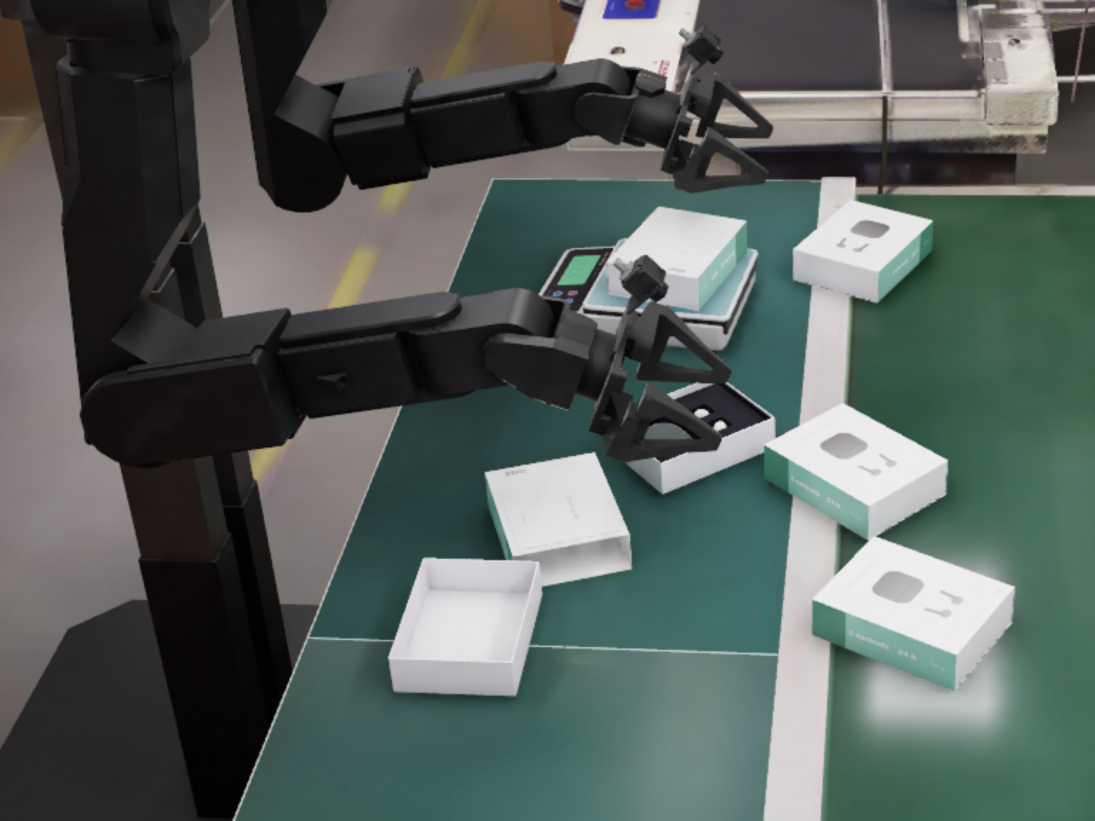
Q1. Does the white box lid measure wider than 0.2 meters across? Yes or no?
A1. No

